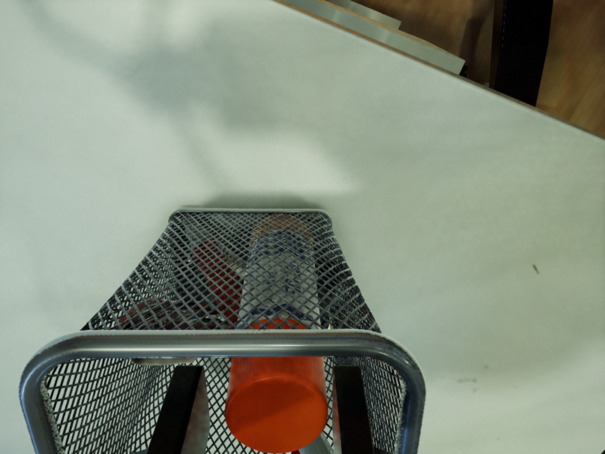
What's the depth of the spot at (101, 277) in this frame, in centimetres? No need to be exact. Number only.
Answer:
24
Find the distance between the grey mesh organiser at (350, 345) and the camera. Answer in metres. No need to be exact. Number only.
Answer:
0.12
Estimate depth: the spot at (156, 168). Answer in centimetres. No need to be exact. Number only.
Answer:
21
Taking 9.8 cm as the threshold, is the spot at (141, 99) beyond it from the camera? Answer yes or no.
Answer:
yes
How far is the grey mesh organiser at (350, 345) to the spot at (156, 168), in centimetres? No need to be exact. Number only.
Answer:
13
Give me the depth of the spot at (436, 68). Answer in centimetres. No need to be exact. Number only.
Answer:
20
